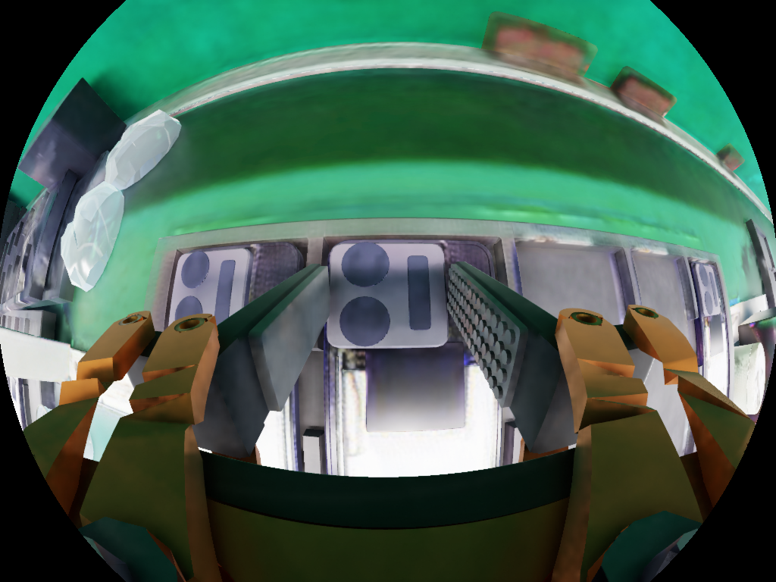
Operator: Does the translucent plastic bag located at [132, 155] appear on the left or right relative to the tool tip?
Robot: Left.
Operator: sideways move needed to align with the phone located at [692, 265]? No need to be exact.
Robot: Right: 26 centimetres.
Operator: Robot, how far forward along the gripper's pointing direction is the translucent plastic bag located at [132, 155] from your fingertips? No need to be exact.
Robot: 8 centimetres.
Operator: Need the vertical delta between the gripper's pointing axis and the translucent plastic bag located at [132, 155] in gripper coordinates. No need to be exact.
Robot: Up: 11 centimetres.
